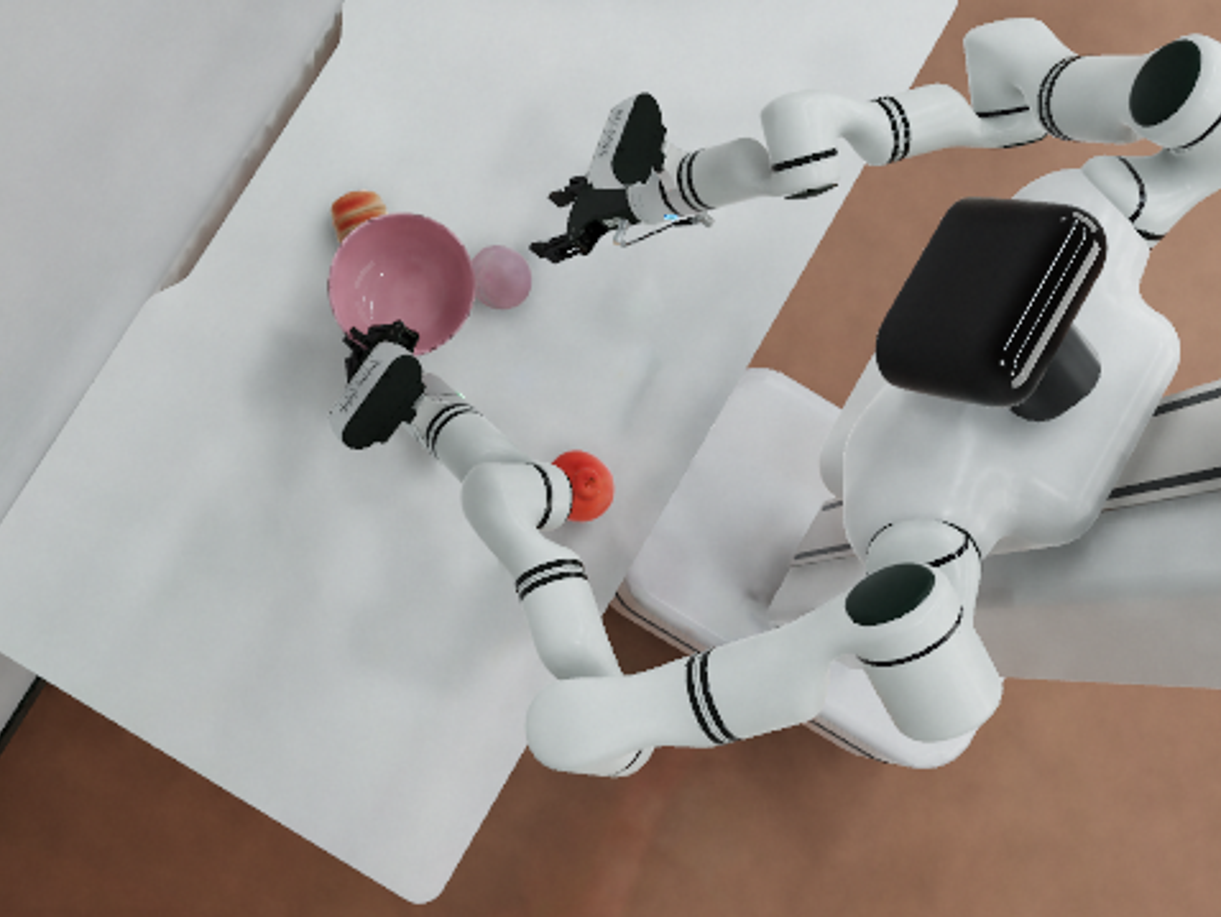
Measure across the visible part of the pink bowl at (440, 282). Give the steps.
True size ~ 14.9 cm
Edges: (329, 272), (474, 293)
Size in the image = sqrt((474 - 329)**2 + (293 - 272)**2) = 147 px
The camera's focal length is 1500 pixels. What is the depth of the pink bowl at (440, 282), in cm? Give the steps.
Depth = focal length * true size / size in the image = 1500 * 14.9 / 147 = 152.0 cm
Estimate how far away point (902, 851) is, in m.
2.343
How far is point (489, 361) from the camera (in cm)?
164.4
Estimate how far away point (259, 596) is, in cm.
159.7
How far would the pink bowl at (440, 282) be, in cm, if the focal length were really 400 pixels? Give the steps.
Depth = focal length * true size / size in the image = 400 * 14.9 / 147 = 40.5 cm
